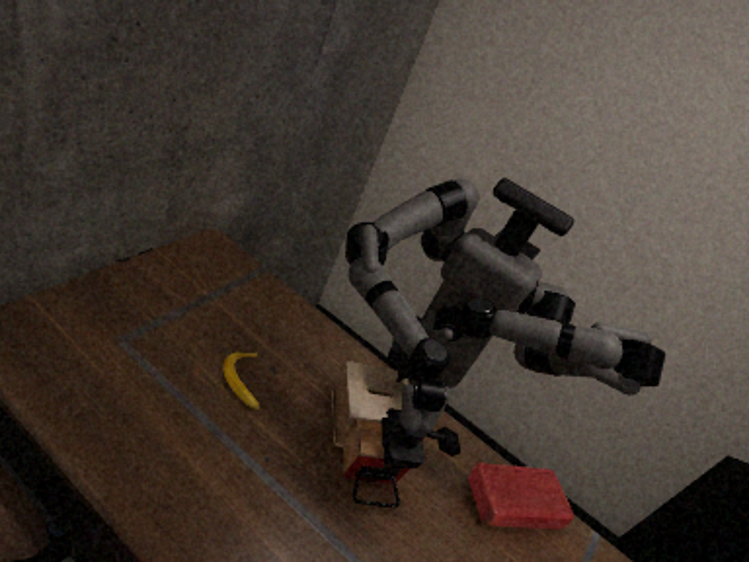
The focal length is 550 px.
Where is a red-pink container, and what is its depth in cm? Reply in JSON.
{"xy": [541, 506], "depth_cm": 117.0}
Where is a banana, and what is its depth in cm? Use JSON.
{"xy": [233, 379], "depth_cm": 119.8}
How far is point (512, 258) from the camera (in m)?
1.223
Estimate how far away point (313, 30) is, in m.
1.463
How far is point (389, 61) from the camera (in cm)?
187.2
